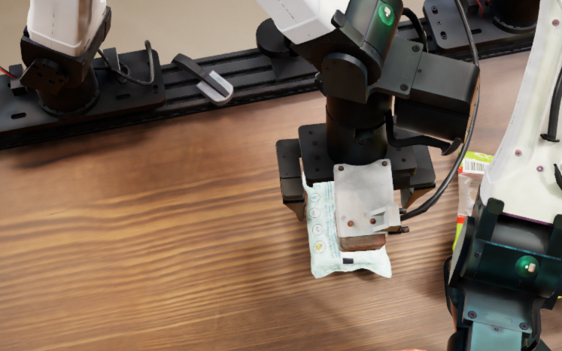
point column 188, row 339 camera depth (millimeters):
914
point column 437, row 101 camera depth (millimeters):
741
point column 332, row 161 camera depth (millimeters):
845
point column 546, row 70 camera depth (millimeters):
626
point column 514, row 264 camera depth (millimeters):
666
